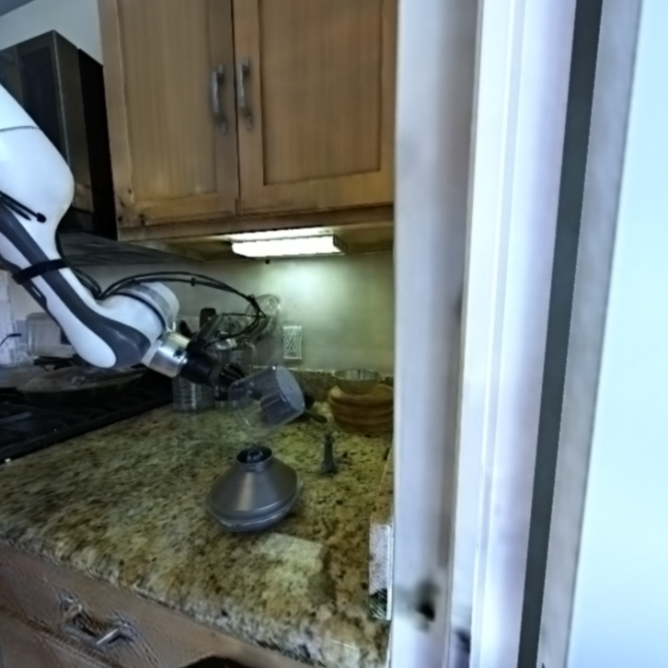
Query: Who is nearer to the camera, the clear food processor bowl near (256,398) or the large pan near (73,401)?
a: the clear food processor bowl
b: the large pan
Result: a: the clear food processor bowl
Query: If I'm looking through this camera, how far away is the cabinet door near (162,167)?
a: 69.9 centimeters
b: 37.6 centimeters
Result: a: 69.9 centimeters
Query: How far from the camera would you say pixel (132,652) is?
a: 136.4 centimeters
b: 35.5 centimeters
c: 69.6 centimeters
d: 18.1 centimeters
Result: b: 35.5 centimeters
